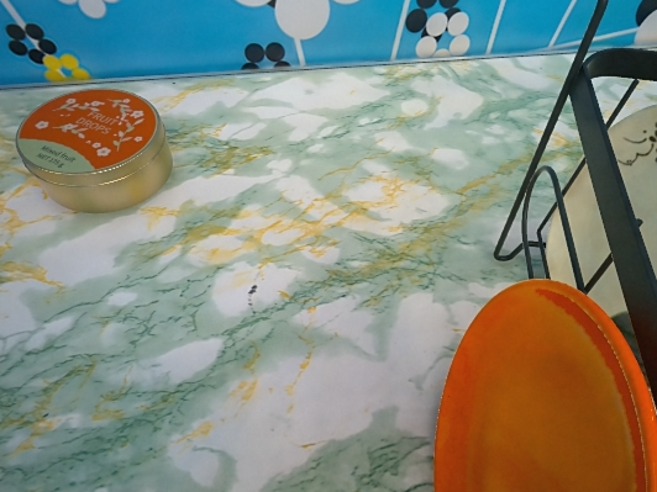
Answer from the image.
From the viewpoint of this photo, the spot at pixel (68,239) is 33.7 cm away.
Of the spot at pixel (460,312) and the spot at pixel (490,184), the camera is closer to the spot at pixel (460,312).
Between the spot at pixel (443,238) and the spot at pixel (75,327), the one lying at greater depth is the spot at pixel (443,238).
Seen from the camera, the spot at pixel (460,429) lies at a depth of 24.2 cm.
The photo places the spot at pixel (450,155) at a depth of 40.8 cm.
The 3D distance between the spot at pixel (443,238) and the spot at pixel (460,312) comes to 6.6 cm.
